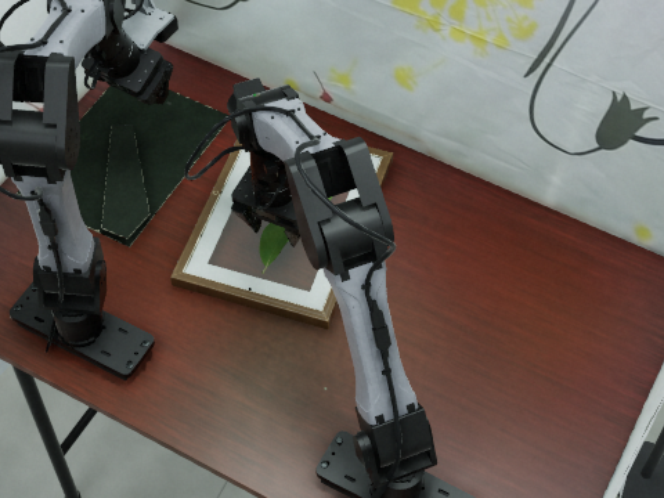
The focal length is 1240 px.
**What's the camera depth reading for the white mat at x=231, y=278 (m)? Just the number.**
1.73

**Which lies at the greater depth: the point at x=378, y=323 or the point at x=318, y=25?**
point at x=318, y=25

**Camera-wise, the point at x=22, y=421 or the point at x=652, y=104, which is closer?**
point at x=652, y=104

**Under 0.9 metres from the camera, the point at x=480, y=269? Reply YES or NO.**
NO

